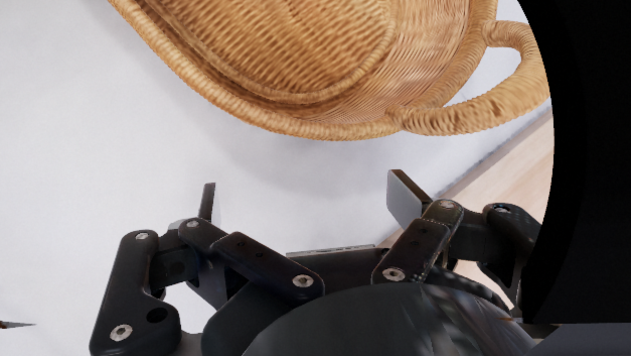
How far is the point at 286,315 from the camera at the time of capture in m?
0.083

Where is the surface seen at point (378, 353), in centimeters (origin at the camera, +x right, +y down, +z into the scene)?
(0.9, 2.8, 7.0)

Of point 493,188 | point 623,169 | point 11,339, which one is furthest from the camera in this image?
point 493,188

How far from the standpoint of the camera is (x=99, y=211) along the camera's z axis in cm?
23.4

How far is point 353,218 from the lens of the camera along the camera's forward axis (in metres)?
0.305

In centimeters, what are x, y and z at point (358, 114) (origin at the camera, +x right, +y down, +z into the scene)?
(2.7, -4.6, 28.0)

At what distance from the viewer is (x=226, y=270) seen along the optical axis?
0.133 meters

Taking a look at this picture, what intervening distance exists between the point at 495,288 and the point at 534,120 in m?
0.159

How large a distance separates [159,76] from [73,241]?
0.122m

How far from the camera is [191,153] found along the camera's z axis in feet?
0.854

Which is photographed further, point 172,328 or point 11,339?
point 11,339

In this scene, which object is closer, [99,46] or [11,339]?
[11,339]

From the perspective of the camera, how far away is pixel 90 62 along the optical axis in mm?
237

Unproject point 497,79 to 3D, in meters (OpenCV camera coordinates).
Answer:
(0.155, -0.090, 0.373)

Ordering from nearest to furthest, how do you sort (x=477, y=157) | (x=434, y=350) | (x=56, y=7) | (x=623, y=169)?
1. (x=623, y=169)
2. (x=434, y=350)
3. (x=56, y=7)
4. (x=477, y=157)

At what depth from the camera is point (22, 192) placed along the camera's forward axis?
0.710 feet

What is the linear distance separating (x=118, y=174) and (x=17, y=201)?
61 millimetres

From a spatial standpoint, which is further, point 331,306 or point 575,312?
point 331,306

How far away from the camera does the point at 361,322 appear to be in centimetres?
7.6

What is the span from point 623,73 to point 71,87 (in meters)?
0.283

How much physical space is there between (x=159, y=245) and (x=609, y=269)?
14.7 centimetres

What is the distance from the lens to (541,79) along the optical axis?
0.225 m

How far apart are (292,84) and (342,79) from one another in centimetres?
4.2
